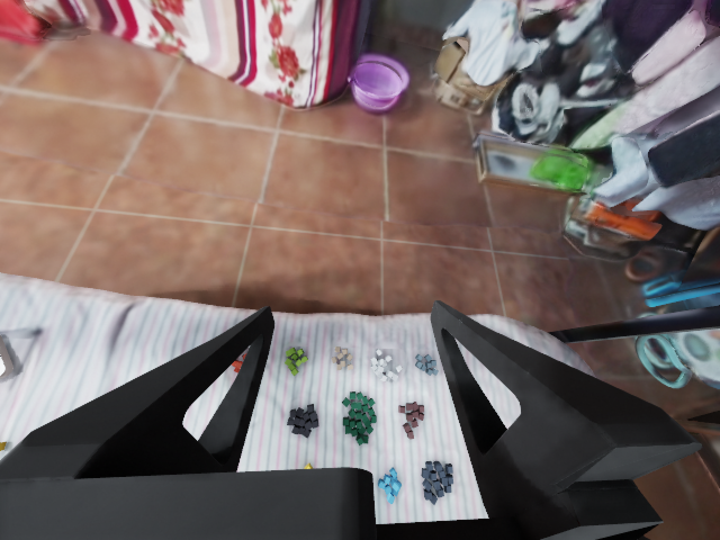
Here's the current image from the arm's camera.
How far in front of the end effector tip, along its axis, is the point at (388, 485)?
1.3 cm
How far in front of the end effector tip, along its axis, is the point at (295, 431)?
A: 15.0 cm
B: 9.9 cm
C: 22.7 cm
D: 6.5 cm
D: 6.5 cm
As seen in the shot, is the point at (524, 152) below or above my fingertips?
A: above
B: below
A: above
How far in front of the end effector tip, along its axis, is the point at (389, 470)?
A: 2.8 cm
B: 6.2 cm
A: 2.8 cm
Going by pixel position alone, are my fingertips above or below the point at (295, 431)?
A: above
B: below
A: above
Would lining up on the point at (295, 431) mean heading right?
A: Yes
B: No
B: No
